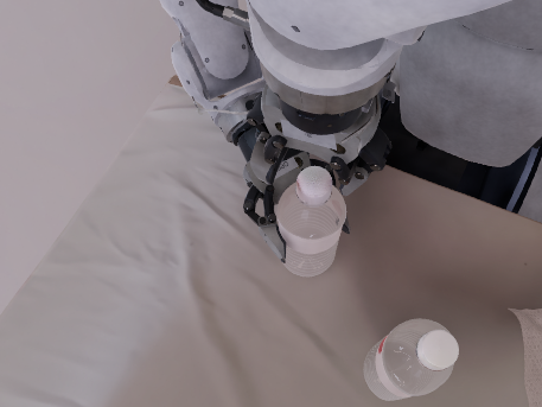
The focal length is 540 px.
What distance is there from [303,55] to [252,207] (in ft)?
1.09

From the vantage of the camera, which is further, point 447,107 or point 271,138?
point 447,107

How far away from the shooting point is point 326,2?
189 millimetres

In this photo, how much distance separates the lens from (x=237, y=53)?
59.4 cm

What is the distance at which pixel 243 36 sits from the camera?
59.3 cm

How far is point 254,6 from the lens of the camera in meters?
0.22

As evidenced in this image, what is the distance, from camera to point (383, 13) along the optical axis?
18.5cm

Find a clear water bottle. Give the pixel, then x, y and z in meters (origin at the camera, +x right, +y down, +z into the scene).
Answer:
(399, 381), at (0.113, 0.158, 0.471)

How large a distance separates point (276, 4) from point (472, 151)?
1.460 ft

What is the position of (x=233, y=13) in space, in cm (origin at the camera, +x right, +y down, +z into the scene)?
(-2.1, -10.7, 30.9)

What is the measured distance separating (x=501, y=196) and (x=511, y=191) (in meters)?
0.03

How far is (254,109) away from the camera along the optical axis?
0.39m

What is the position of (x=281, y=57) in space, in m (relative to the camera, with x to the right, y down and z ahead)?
(0.005, -0.073, 0.273)

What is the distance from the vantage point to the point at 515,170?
0.86 m

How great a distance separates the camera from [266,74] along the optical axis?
0.30 meters

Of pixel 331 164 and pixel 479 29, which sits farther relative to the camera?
pixel 479 29

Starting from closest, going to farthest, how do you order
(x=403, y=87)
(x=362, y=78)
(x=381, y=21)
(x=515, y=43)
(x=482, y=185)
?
(x=381, y=21) < (x=362, y=78) < (x=515, y=43) < (x=403, y=87) < (x=482, y=185)

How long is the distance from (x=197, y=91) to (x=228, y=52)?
0.06 meters
